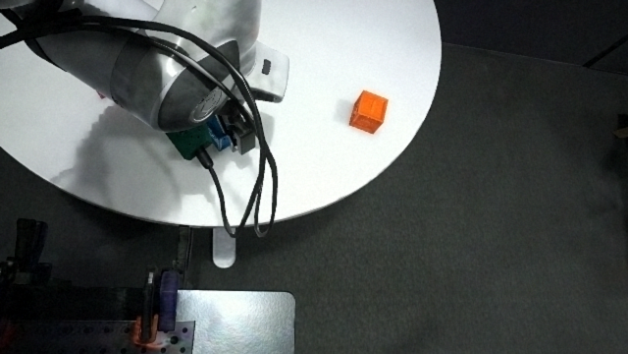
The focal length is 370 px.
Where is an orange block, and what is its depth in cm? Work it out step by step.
Location: (368, 103)
Edge pixels: (362, 129), (375, 94)
Apparent span = sqrt((375 - 362)^2 + (129 - 94)^2) = 37 px
Physical span: about 7.3 cm
Depth = focal length * physical span / apparent span = 370 * 7.3 / 37 = 73.0 cm
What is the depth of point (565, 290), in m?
1.60
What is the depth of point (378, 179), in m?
1.56
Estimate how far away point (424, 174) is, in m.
1.62
